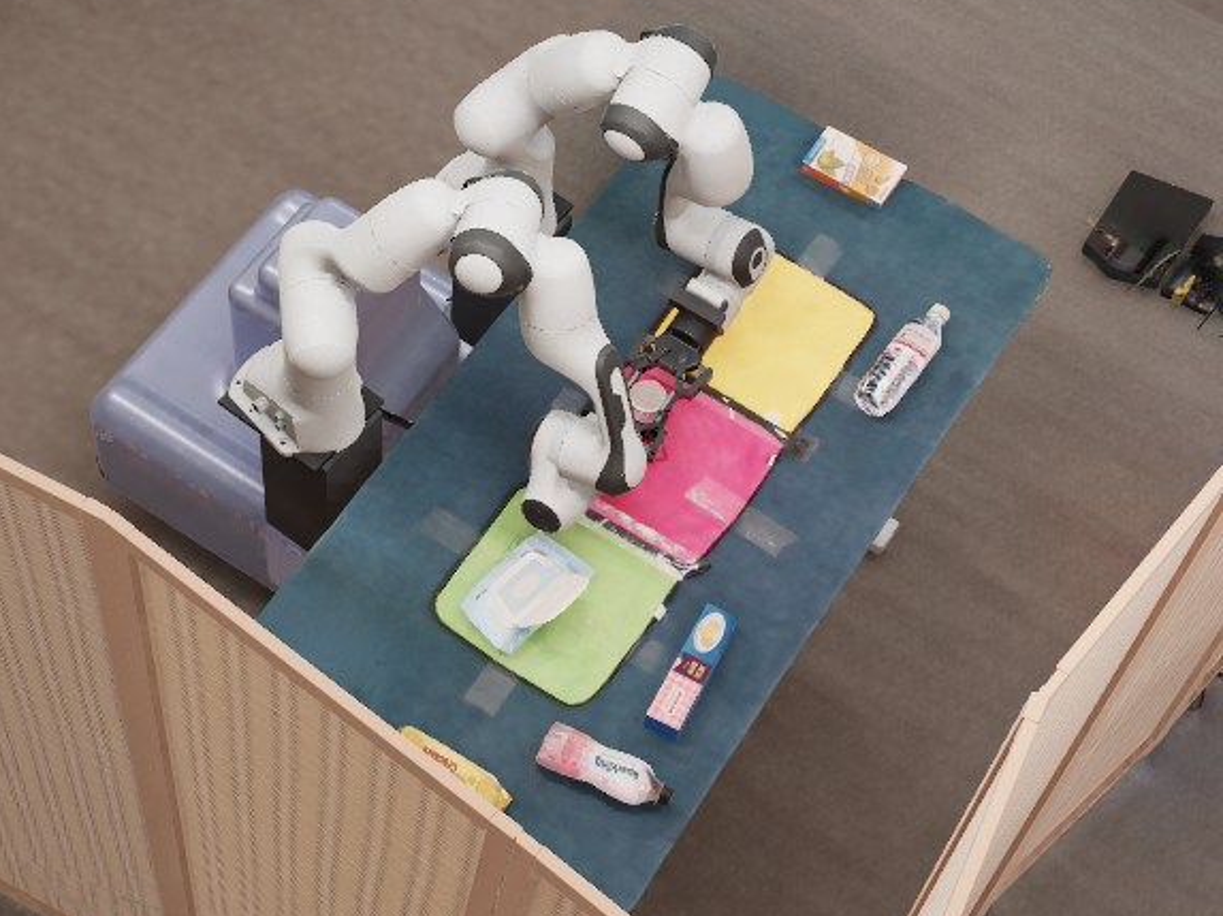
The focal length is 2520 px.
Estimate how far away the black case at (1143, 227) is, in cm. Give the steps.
True span ≈ 17.4 cm
Opposite edges: (1108, 205), (1180, 251)
Span in the image = √((1180 - 1108)² + (251 - 205)²) = 85 px
Distance = focal length · true span / span in the image = 2520 · 17.4 / 85 = 515.9 cm
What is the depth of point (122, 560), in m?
2.811
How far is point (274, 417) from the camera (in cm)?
397.7
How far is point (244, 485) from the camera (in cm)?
433.1
